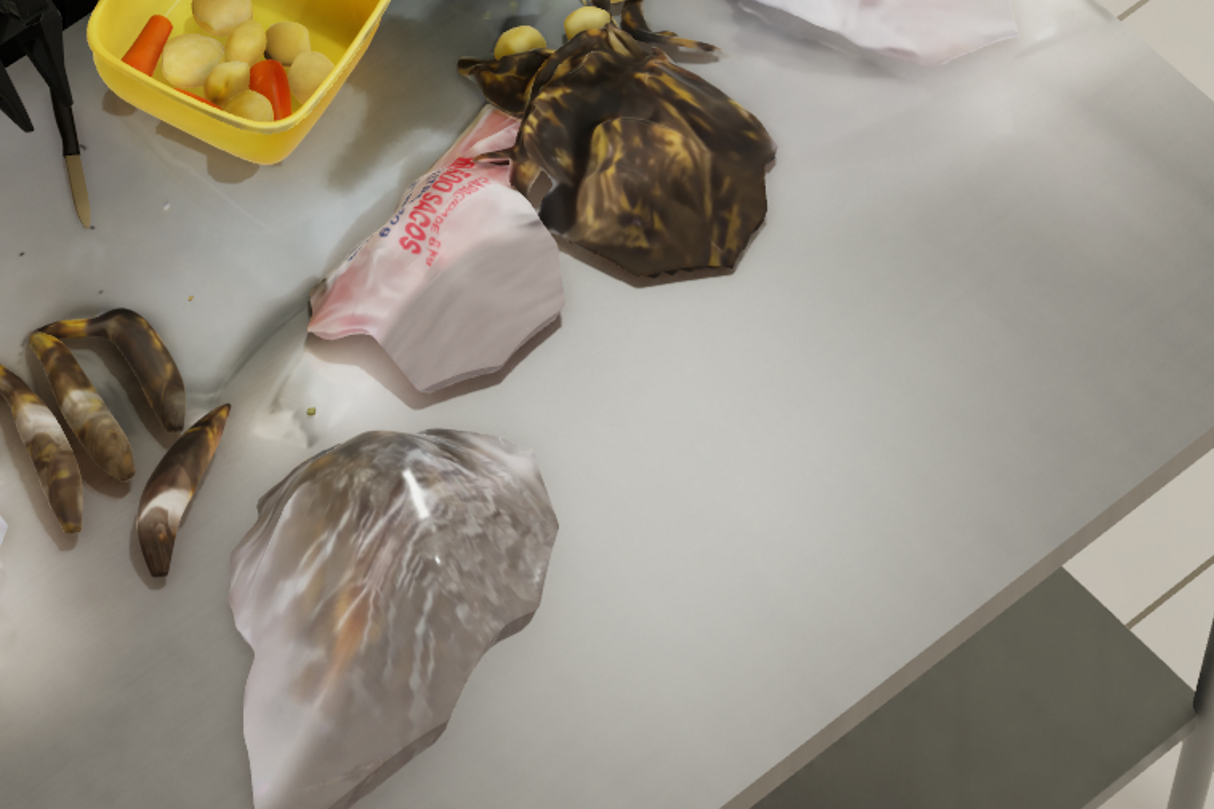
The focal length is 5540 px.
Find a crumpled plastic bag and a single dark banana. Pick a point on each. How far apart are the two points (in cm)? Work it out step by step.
Crumpled plastic bag: pixel (402, 595), depth ≈ 422.0 cm
Single dark banana: pixel (157, 508), depth ≈ 429.1 cm
Difference in the image plane ≈ 20.1 cm
Depth difference = 429.1 - 422.0 = 7.1 cm
Total distance = √(difference in the image plane² + depth difference²) = √(20.1² + 7.1²) = 21.3 cm
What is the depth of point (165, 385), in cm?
436.2
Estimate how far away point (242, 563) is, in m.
4.29
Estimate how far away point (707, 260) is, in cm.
447.0
